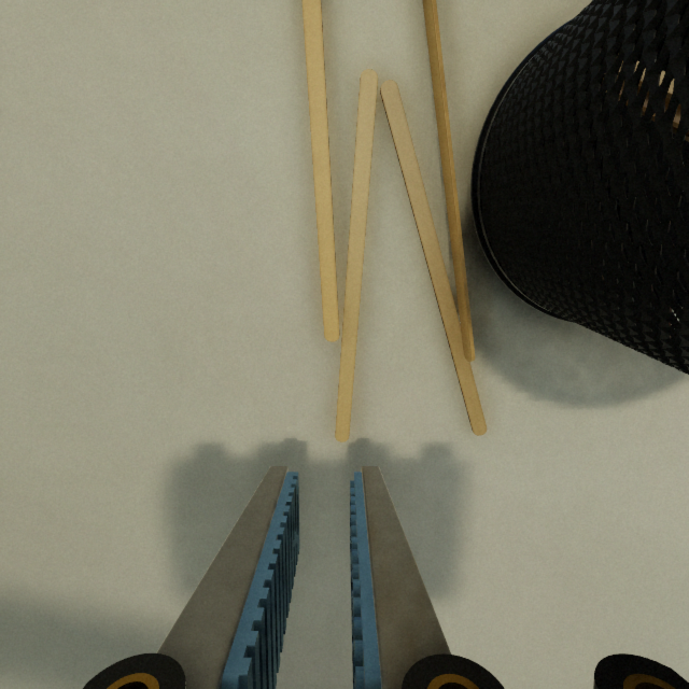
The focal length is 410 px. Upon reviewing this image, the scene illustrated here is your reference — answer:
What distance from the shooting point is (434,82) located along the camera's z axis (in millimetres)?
109

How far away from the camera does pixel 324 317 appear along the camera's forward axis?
0.13m

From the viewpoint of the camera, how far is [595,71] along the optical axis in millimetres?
62

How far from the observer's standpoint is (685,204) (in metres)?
0.12

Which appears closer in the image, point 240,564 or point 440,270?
point 240,564

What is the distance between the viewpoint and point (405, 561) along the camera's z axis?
2.80 inches

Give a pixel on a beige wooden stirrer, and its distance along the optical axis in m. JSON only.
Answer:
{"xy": [354, 264], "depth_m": 0.123}

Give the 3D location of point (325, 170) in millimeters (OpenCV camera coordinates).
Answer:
(-5, -48, 115)

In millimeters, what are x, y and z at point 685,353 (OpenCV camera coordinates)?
(49, 1, 60)

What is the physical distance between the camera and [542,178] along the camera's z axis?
0.08 metres

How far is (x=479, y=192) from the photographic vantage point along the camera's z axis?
113 mm

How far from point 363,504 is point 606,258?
0.219 feet

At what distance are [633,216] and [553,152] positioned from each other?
0.02m

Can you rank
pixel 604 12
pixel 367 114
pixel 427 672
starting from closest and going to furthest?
pixel 427 672 → pixel 604 12 → pixel 367 114

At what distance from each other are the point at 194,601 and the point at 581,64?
0.339 ft

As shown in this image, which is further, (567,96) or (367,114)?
(367,114)

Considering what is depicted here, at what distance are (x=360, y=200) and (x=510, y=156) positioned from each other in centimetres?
4.2

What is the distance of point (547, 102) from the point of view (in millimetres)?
77
